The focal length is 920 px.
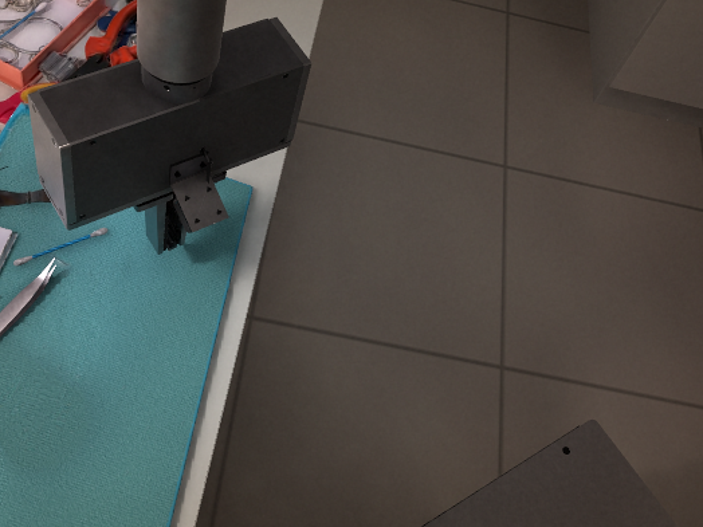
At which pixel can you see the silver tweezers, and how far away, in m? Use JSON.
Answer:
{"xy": [3, 321], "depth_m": 0.653}

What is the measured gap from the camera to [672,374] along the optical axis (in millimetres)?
1675

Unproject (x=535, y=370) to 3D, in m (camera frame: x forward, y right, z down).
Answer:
(1.617, 0.324, 0.188)

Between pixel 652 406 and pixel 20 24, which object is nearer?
pixel 20 24

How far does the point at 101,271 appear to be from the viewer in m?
0.700

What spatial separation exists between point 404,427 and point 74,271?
2.966 feet

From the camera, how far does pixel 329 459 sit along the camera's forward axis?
1.450 meters

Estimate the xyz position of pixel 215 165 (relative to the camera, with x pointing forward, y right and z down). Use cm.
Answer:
(59.9, -8.9, -6.4)

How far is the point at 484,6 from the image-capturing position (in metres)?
2.093

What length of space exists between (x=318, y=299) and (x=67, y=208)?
1.065 m

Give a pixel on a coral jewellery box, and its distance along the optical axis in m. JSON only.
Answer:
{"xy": [74, 24], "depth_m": 0.806}

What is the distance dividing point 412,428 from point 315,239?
1.270 feet

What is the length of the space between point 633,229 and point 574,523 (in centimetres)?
93.3

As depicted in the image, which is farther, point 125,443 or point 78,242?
point 78,242

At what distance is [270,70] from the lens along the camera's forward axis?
55.6 centimetres

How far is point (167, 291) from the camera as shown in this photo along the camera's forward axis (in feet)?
2.307

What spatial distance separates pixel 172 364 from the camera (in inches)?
26.50

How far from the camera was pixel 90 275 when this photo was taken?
696 mm

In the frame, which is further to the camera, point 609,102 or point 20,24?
point 609,102
